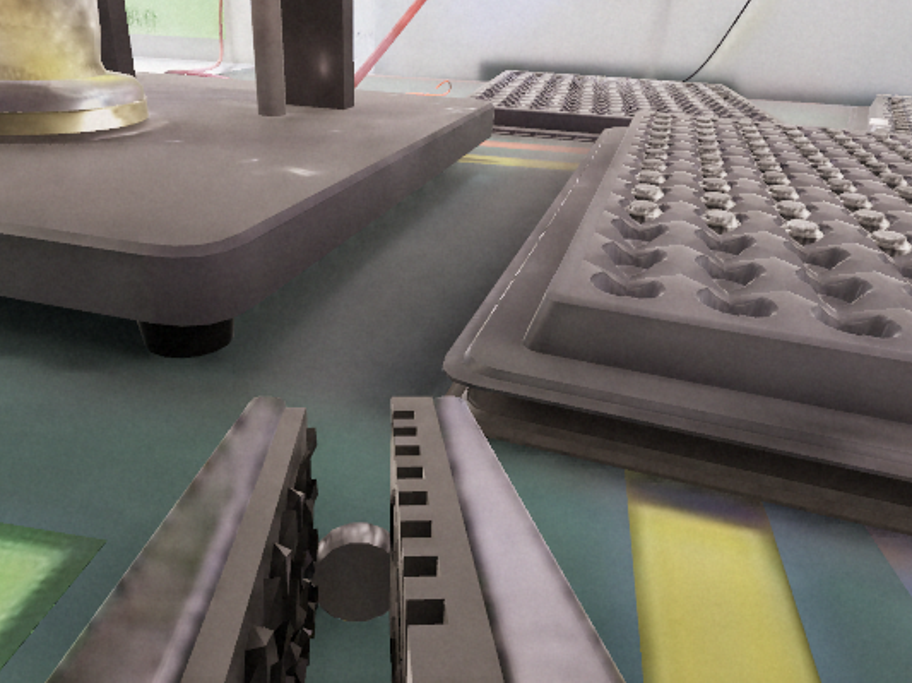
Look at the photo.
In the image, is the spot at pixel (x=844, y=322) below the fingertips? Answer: No.
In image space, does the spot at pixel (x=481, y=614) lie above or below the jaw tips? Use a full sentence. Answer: The spot at pixel (x=481, y=614) appears below the jaw tips in the frame.
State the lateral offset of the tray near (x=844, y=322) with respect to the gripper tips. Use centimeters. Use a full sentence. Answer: To line the gripper up with the tray near (x=844, y=322), it needs to move 8.4 centimetres to the right.
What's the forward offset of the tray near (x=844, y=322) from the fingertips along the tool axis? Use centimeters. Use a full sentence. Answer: Along the tool axis, the tray near (x=844, y=322) sits beyond the tool tip by 4.5 centimetres.
